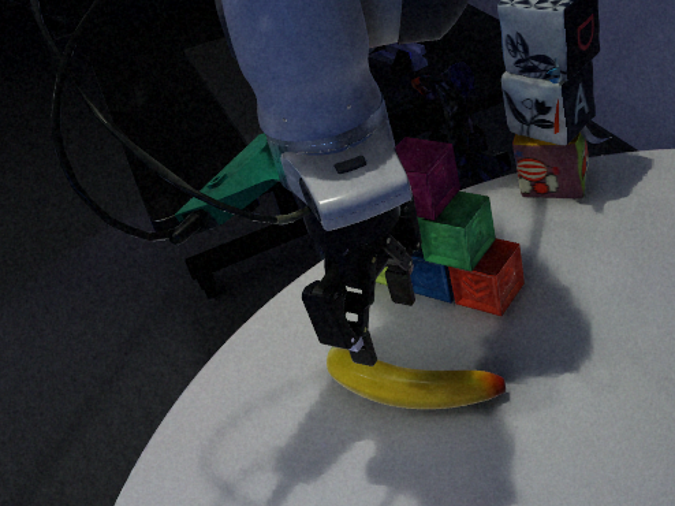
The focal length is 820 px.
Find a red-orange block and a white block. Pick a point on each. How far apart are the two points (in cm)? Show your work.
Red-orange block: at (498, 291), depth ≈ 79.5 cm
White block: at (570, 115), depth ≈ 88.8 cm
Offset in the image plane ≈ 20.3 cm
Depth offset = 88.8 - 79.5 = 9.3 cm
Total distance = √(offset in the image plane² + depth offset²) = √(20.3² + 9.3²) = 22.3 cm
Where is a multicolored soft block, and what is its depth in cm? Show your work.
Position in the image: (551, 167)
Opposite edges: (516, 166), (588, 165)
Apparent size = √((588 - 516)² + (166 - 165)²) = 72 px
True size ≈ 8.4 cm
Distance from the camera = focal length × true size / apparent size = 820 × 8.4 / 72 = 95.7 cm
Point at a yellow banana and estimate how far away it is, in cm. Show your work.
Position in the image: (433, 387)
Opposite edges: (328, 370), (494, 397)
Apparent size = √((494 - 328)² + (397 - 370)²) = 168 px
True size ≈ 15.6 cm
Distance from the camera = focal length × true size / apparent size = 820 × 15.6 / 168 = 76.1 cm
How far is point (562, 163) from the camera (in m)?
0.928
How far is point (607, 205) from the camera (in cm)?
93.6
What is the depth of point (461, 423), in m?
0.716
